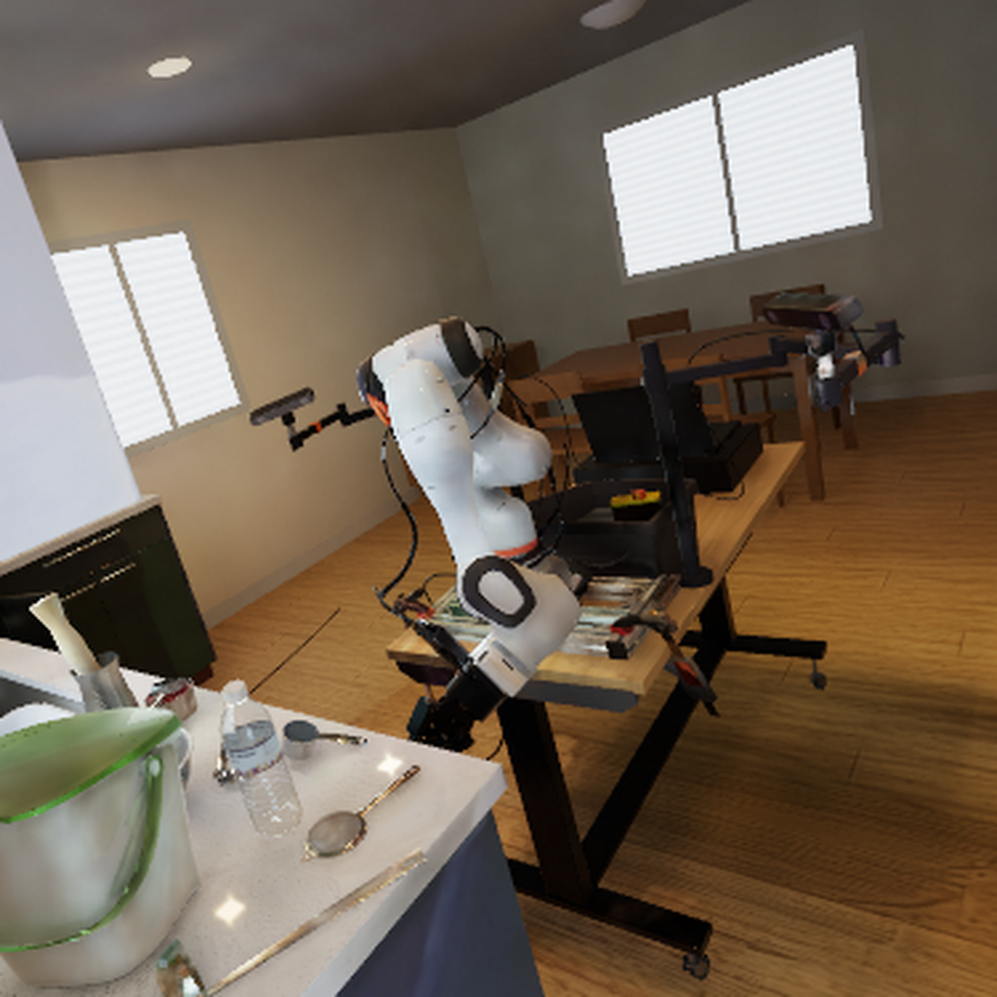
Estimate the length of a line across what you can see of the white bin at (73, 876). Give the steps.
Actual span: about 27.4 cm
Opposite edges: (34, 723), (66, 985)
Span in the image = sqrt((66 - 34)^2 + (985 - 723)^2) = 264 px
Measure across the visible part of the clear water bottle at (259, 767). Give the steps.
Actual span: about 17.8 cm
Opposite edges: (237, 702), (282, 834)
Span in the image = sqrt((282 - 237)^2 + (834 - 702)^2) = 139 px
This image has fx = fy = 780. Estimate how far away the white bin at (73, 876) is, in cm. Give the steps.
Depth = focal length * actual span / span in the image = 780 * 27.4 / 264 = 81.0 cm
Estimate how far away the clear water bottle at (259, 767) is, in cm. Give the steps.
Depth = focal length * actual span / span in the image = 780 * 17.8 / 139 = 99.9 cm
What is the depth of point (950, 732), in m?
2.084
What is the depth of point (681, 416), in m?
2.021
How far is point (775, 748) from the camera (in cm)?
220.6
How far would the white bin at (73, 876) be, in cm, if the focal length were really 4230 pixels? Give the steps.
Depth = focal length * actual span / span in the image = 4230 * 27.4 / 264 = 439.0 cm
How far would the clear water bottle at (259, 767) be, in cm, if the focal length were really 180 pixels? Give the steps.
Depth = focal length * actual span / span in the image = 180 * 17.8 / 139 = 23.1 cm
